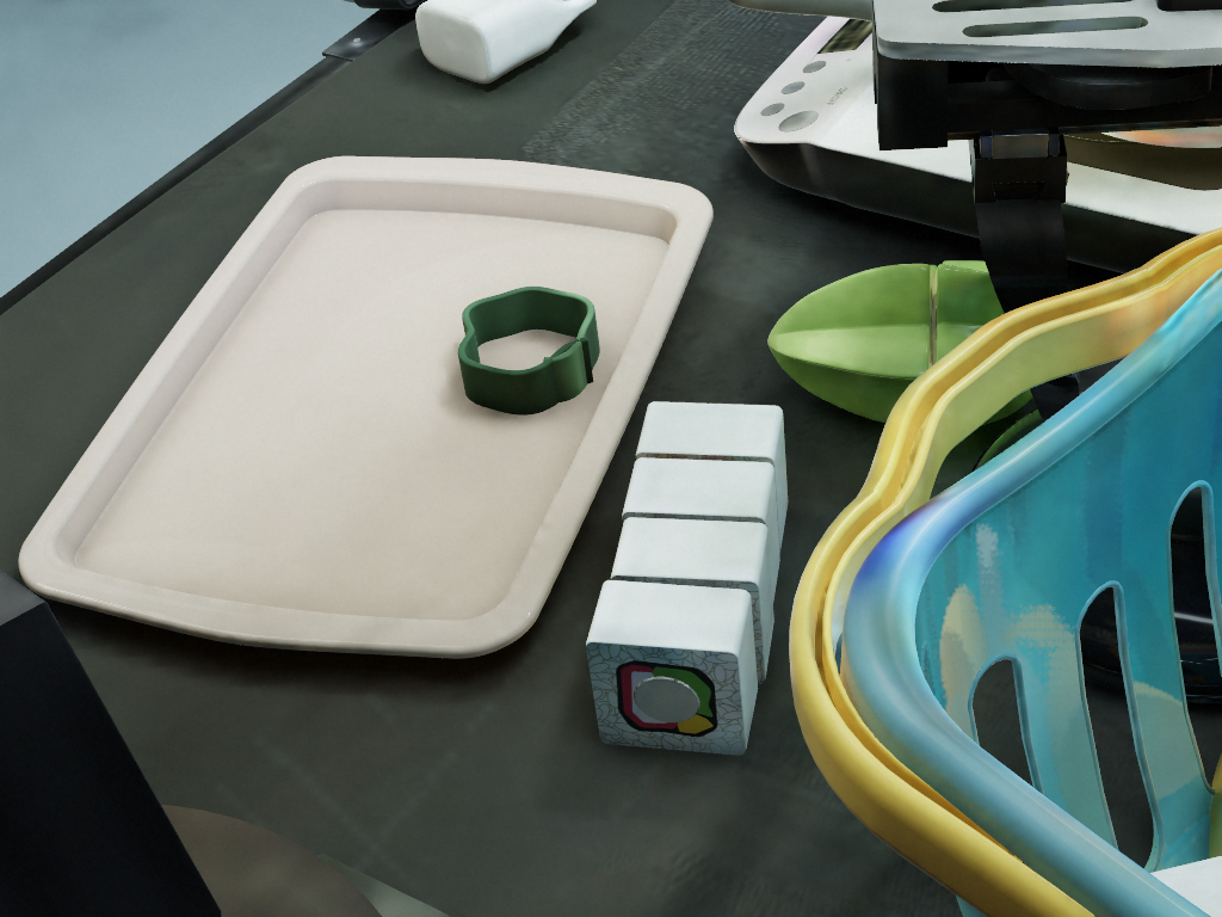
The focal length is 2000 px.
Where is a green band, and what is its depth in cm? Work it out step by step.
Pixel: (522, 392)
Edges: (459, 359), (598, 341)
Size in pixels = sqrt((598 - 459)^2 + (359 - 341)^2) = 140 px
True size: about 4.3 cm
Distance = focal length * true size / size in pixels = 2000 * 4.3 / 140 = 61.4 cm
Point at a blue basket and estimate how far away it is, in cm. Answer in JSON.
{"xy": [907, 728], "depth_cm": 31.2}
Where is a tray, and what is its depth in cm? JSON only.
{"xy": [287, 459], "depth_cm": 57.9}
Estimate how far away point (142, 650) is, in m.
0.530
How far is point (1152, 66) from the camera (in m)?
0.416
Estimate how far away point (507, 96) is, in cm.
73.0
